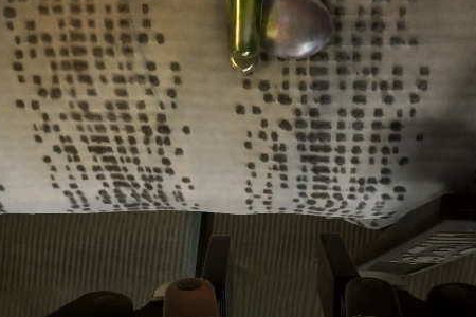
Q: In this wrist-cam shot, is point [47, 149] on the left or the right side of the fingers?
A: left
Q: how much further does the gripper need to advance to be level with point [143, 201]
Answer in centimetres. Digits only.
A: 13.6
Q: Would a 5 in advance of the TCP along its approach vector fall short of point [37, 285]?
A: Yes
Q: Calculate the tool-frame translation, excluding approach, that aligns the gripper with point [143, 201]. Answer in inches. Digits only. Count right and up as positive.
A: -3.1, -0.6
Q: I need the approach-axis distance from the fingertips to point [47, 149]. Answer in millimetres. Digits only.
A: 116
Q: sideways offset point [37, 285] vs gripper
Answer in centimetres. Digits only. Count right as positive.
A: -20.9
